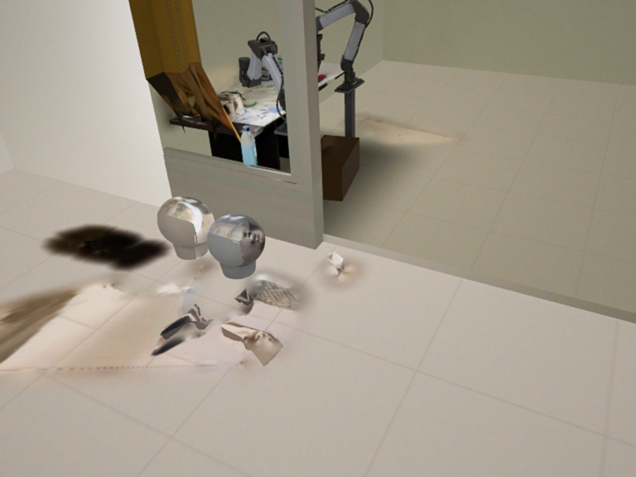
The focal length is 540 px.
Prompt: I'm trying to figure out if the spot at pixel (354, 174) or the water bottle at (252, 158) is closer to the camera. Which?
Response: The water bottle at (252, 158).

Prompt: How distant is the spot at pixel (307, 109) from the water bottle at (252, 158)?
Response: 0.44 metres.

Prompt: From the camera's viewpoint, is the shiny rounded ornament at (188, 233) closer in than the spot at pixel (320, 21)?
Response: Yes.

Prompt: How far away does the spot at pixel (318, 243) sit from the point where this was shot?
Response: 2.54 metres.

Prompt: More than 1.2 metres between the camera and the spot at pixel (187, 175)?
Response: Yes.

